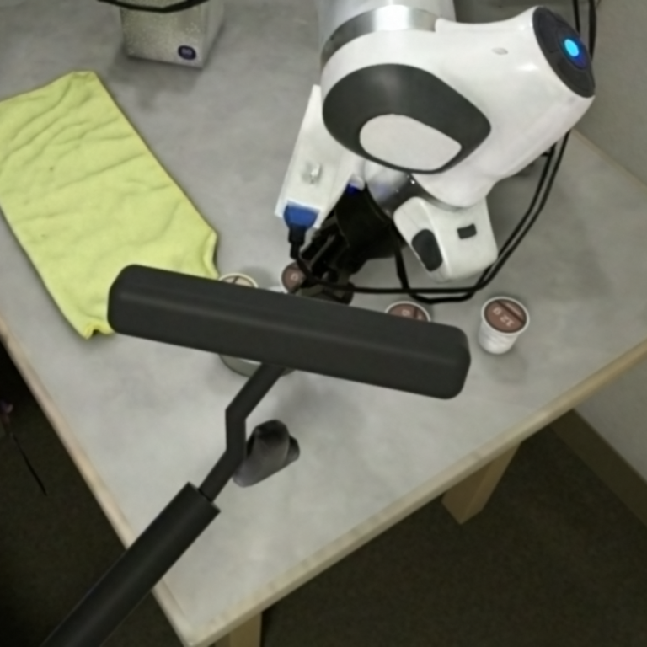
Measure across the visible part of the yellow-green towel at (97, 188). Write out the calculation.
Actual span: about 20.0 cm
Edge pixels: (16, 237), (153, 156)
Apparent span = sqrt((153 - 16)^2 + (237 - 156)^2) = 159 px
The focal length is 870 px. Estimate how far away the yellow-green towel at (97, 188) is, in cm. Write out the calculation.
Depth = focal length * actual span / apparent span = 870 * 20.0 / 159 = 109.4 cm
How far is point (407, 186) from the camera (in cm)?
65.9
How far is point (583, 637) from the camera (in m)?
1.499
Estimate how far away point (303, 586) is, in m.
1.556
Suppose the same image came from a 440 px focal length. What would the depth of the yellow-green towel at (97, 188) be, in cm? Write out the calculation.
Depth = focal length * actual span / apparent span = 440 * 20.0 / 159 = 55.3 cm
